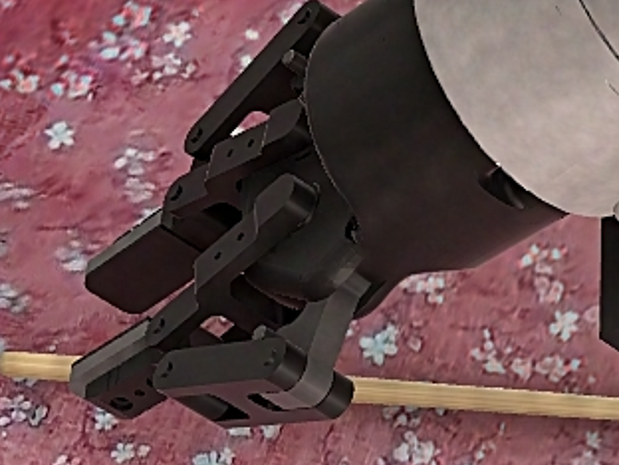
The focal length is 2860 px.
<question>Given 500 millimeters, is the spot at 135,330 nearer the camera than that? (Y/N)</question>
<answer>N</answer>
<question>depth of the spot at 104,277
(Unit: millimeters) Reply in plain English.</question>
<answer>By my estimate, the spot at 104,277 is 833 millimeters from the camera.</answer>
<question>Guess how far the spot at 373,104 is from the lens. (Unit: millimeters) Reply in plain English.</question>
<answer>The camera is separated from the spot at 373,104 by 713 millimeters.</answer>
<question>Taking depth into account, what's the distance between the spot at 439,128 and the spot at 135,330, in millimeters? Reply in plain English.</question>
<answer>A string stretched from the spot at 439,128 to the spot at 135,330 would measure 133 millimeters.</answer>
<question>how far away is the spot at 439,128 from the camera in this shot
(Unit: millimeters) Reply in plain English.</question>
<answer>Measured from the camera, the spot at 439,128 is 703 millimeters away.</answer>
